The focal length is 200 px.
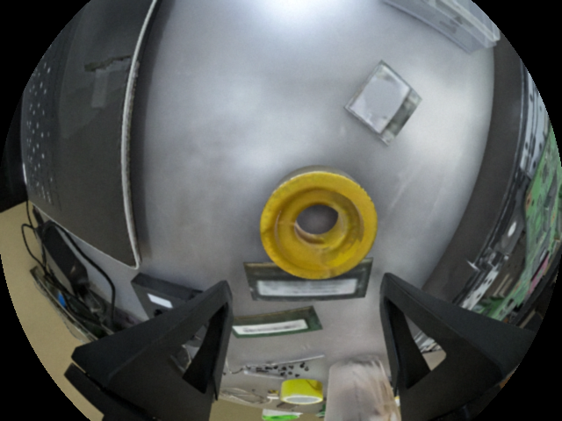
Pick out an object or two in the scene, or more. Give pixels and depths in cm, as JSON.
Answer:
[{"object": "yellow white tape roll", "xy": [303, 388], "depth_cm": 14.5}, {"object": "small grey square", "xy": [386, 117], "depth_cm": 6.4}, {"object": "green ram stick", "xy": [307, 316], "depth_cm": 10.8}, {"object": "black laptop charger", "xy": [80, 284], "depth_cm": 13.1}]

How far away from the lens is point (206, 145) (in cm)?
7.9

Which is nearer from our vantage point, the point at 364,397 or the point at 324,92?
the point at 324,92

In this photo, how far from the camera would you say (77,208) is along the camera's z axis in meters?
0.09

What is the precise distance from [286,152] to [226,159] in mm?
26

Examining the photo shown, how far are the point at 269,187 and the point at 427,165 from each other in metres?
0.07

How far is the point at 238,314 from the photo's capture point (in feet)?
0.39

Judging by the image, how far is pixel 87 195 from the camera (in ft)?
0.26

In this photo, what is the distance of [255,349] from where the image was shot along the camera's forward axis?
5.38 inches

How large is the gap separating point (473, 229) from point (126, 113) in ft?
0.58

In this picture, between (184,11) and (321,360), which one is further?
(321,360)

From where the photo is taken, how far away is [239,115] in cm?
7.3

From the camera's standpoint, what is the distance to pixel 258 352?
138mm

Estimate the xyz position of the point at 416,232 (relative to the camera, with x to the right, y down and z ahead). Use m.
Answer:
(0.069, 0.011, 0.083)

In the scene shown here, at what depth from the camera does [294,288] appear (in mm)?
100

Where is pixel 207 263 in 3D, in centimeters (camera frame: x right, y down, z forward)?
(-4.2, 3.0, 10.3)

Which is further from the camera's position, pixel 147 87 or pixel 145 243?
pixel 145 243

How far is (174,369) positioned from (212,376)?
144mm
